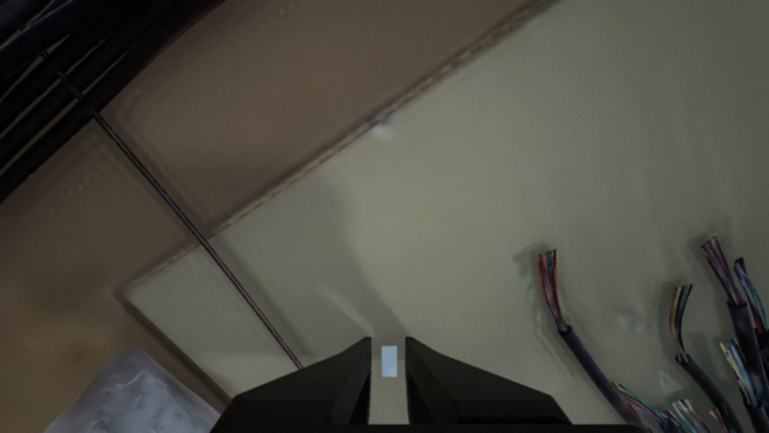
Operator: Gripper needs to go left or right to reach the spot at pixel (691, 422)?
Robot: right
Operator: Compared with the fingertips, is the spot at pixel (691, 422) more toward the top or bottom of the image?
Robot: bottom
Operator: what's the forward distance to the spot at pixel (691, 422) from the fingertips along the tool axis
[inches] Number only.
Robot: 0.4
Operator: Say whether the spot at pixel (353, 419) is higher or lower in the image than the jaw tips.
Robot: lower
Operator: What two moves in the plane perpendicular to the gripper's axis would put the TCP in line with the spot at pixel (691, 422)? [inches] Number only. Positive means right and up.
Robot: 5.5, -1.6
